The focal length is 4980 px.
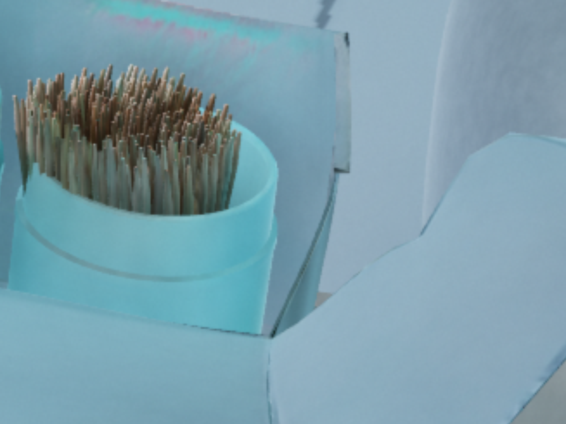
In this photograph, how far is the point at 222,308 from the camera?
38.29 inches

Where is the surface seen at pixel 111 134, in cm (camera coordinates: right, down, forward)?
(-3.3, -1.5, 96.9)

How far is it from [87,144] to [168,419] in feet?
0.51

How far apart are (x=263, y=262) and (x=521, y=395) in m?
0.18

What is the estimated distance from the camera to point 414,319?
0.83 meters

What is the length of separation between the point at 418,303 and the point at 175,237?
5.18 inches

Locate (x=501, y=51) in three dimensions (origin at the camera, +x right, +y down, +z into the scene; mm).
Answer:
(57, -42, 1306)

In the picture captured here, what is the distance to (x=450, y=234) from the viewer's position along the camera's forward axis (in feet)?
2.79

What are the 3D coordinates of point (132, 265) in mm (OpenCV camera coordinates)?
(-29, 10, 963)

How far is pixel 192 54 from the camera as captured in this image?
1013 mm

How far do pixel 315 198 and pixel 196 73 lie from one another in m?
0.04

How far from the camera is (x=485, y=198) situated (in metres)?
0.85

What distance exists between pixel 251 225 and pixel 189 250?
1.5cm

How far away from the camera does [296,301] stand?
0.92m

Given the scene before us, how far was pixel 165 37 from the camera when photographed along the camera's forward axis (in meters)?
1.01

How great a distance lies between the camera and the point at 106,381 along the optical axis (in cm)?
83.6

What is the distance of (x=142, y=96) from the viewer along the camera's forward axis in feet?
3.22
